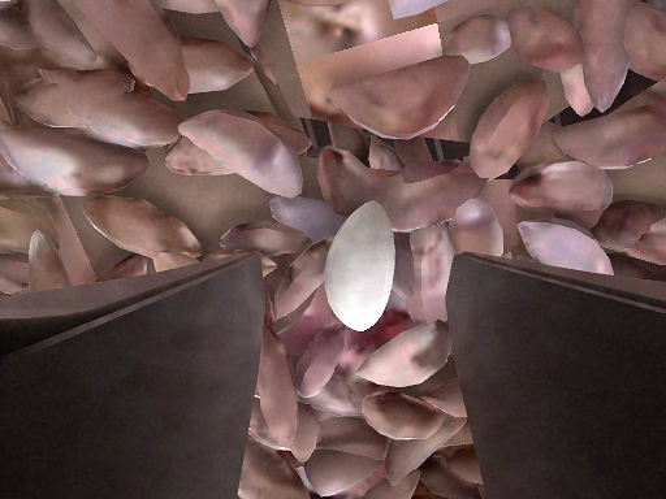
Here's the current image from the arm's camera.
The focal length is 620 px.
Can you tell which is nearer the fingertips, pixel (185, 217) or pixel (662, 50)? Pixel (185, 217)
Quick sanity check: is pixel (279, 242) closer than 0.4 inches to the end effector tips? No
